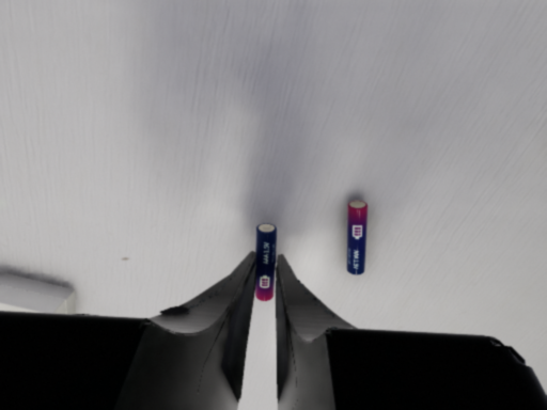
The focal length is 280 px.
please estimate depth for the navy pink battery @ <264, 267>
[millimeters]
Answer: Depth: 137 mm.
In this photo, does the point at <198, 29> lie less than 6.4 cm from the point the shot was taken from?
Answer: No.
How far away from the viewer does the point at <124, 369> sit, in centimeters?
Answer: 2.6 cm or so.
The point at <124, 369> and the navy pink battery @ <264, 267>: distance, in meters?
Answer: Roughly 0.112 m.
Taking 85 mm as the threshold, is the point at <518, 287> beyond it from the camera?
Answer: Yes.
